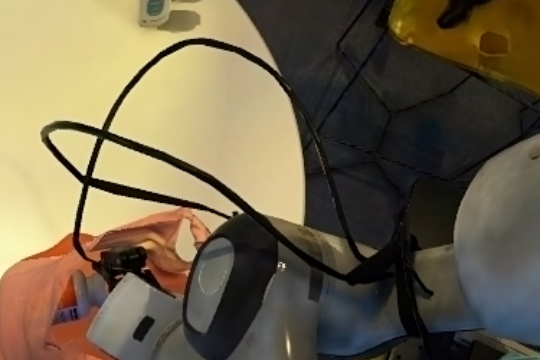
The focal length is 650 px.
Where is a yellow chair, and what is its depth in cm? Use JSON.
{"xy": [534, 42], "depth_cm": 148.7}
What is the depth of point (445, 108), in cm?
224.4
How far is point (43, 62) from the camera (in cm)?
82.0
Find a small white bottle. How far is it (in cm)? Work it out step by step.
Pixel: (154, 7)
Edges: (135, 0), (171, 0)
Apparent size = 171 - 135 = 36 px
Actual size ≈ 4.7 cm
Depth = focal length * actual size / apparent size = 650 * 4.7 / 36 = 84.9 cm
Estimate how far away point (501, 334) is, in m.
0.32
